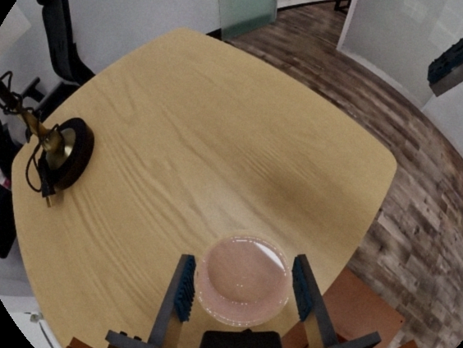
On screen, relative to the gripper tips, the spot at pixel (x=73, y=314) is lower.
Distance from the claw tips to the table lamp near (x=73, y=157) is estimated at 11 inches.
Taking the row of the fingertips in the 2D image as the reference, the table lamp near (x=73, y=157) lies above it.
